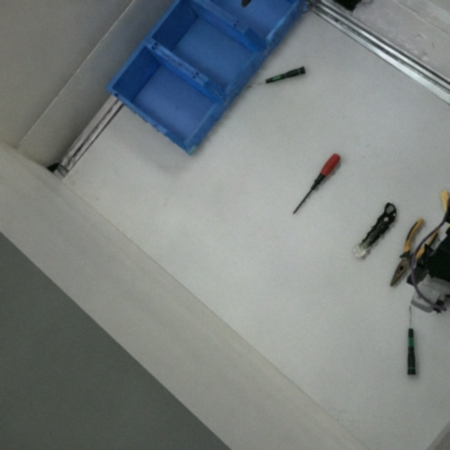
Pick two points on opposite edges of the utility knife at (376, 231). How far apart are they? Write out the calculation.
Real span ~ 13.9 cm
Edge pixels: (358, 257), (394, 206)
Apparent span = sqrt((394 - 358)**2 + (257 - 206)**2) = 62 px
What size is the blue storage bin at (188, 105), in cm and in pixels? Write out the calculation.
Real span ~ 26.2 cm
Edge pixels: (124, 63), (210, 129)
Apparent span = sqrt((210 - 124)**2 + (129 - 63)**2) = 108 px
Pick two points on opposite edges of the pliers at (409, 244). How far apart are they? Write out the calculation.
Real span ~ 13.7 cm
Edge pixels: (398, 279), (418, 219)
Apparent span = sqrt((418 - 398)**2 + (279 - 219)**2) = 63 px
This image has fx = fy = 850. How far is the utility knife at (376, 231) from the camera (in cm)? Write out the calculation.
Distance = focal length * real span / apparent span = 850 * 13.9 / 62 = 190.6 cm
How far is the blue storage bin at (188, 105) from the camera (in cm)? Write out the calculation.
Distance = focal length * real span / apparent span = 850 * 26.2 / 108 = 206.2 cm
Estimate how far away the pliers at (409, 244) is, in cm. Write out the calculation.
Distance = focal length * real span / apparent span = 850 * 13.7 / 63 = 184.8 cm
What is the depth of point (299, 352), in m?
1.88
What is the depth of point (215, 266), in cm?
198.7
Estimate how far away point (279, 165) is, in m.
2.00
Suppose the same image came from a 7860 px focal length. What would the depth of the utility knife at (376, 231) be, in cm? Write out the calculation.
Distance = focal length * real span / apparent span = 7860 * 13.9 / 62 = 1762.2 cm
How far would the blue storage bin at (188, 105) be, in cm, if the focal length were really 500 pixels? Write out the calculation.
Distance = focal length * real span / apparent span = 500 * 26.2 / 108 = 121.3 cm
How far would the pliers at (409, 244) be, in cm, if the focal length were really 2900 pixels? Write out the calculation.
Distance = focal length * real span / apparent span = 2900 * 13.7 / 63 = 630.6 cm
